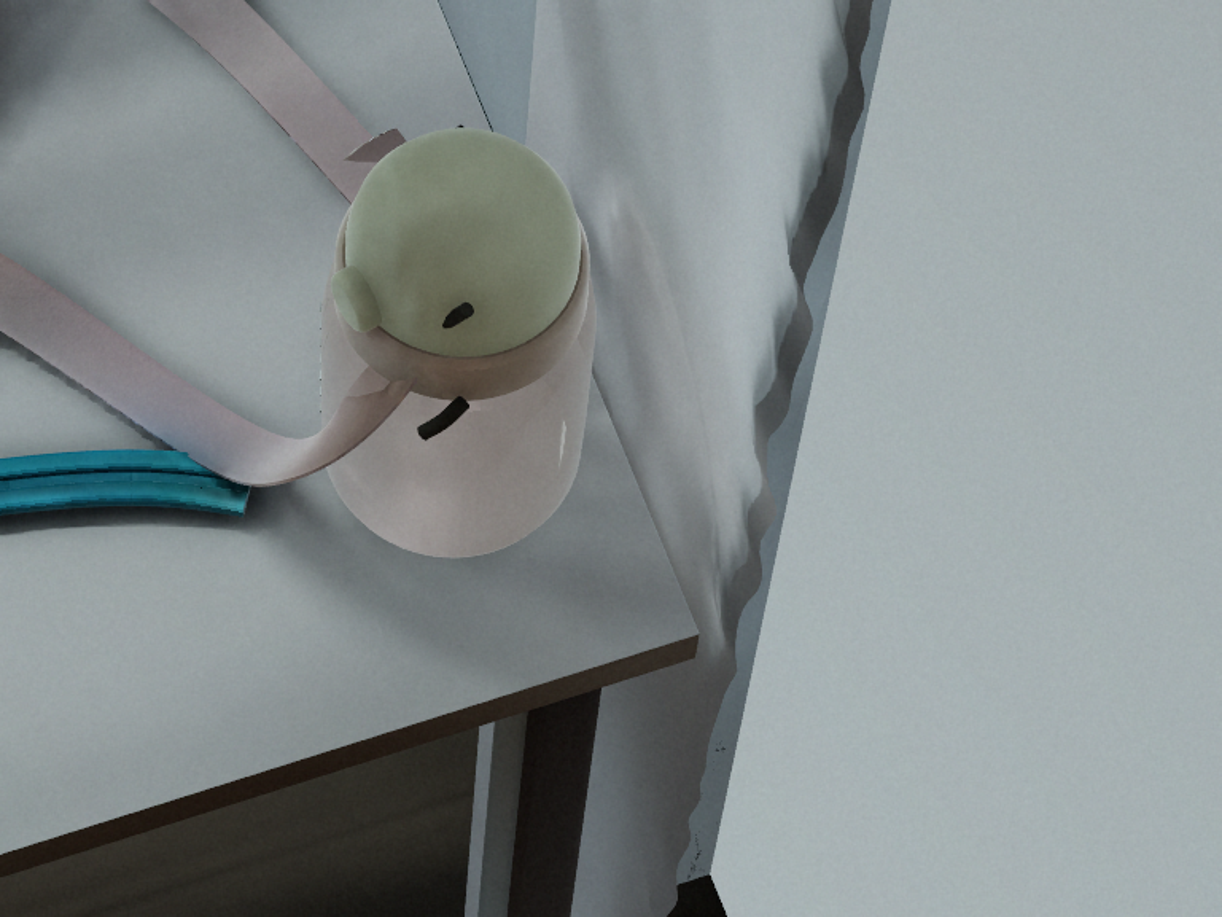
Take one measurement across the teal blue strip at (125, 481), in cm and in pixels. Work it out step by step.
Actual span ≈ 2.1 cm
Edge pixels: (125, 448), (125, 505)
Span in pixels = 505 − 448 = 57 px
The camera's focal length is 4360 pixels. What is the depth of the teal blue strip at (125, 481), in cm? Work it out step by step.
Distance from the camera = focal length × actual span / span in pixels = 4360 × 2.1 / 57 = 160.6 cm
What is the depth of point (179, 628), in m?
1.534
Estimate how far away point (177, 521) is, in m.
1.554
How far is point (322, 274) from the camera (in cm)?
160.5
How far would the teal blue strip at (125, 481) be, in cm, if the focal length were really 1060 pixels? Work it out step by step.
Distance from the camera = focal length × actual span / span in pixels = 1060 × 2.1 / 57 = 39.1 cm
